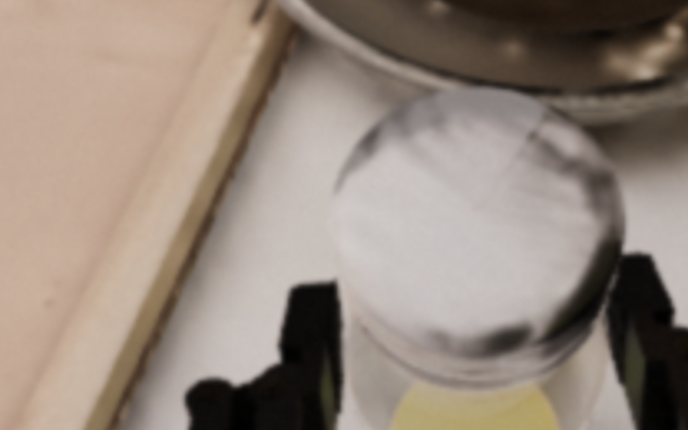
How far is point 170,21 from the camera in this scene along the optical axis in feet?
1.260

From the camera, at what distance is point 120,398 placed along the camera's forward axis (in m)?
0.317

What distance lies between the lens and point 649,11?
1.068 feet

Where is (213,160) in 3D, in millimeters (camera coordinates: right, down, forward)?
(-46, -20, 337)

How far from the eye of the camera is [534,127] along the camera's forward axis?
0.418ft

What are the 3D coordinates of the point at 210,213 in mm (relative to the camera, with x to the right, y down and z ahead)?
(-47, -1, 343)

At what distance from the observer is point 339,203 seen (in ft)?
0.414

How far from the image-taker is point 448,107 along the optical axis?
0.428ft

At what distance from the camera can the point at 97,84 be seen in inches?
14.74

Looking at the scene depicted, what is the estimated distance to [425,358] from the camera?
0.121 m

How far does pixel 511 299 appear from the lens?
0.384 feet

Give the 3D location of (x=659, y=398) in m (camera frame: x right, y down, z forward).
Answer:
(0.052, 0.030, 0.146)
